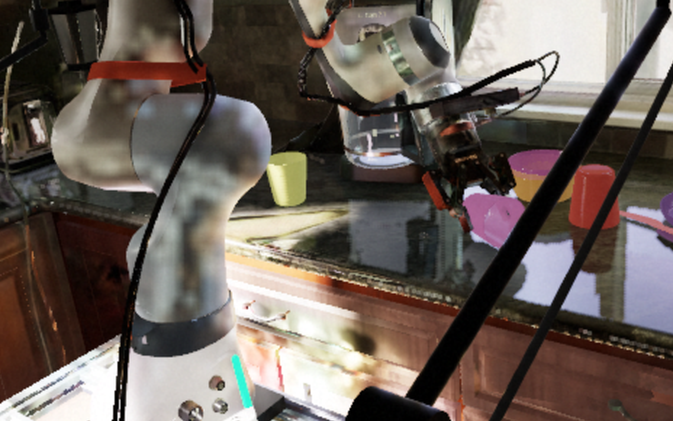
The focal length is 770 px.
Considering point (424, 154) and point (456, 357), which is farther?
point (424, 154)

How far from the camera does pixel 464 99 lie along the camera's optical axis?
3.628 feet

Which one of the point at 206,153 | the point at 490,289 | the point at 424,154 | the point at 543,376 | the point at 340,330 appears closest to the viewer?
the point at 490,289

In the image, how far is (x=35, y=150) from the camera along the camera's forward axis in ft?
5.845

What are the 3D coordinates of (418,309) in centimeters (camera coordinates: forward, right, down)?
(113.8, 12.1, 14.6)

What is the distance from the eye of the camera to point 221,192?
2.606ft

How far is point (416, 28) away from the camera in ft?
3.614

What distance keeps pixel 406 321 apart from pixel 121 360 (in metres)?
0.514

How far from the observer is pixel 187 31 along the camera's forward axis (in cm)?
79.6

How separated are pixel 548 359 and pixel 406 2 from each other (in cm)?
66.1

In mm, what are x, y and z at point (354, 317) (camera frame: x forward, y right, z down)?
(1209, 28, 167)

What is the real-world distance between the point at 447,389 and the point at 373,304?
16.5 centimetres

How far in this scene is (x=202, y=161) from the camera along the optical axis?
2.531 feet

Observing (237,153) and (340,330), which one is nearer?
(237,153)

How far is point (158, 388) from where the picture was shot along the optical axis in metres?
0.844

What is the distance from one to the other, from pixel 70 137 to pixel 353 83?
456mm

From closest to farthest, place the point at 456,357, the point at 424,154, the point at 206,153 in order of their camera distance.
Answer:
the point at 456,357 → the point at 206,153 → the point at 424,154

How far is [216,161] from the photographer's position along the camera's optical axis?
0.769 m

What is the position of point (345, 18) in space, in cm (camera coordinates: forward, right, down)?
(137.5, 1.7, -34.8)

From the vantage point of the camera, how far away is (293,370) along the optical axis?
133.8 centimetres

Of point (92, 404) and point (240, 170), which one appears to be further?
point (92, 404)

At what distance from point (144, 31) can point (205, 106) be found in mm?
102

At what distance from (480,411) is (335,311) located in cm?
26.7
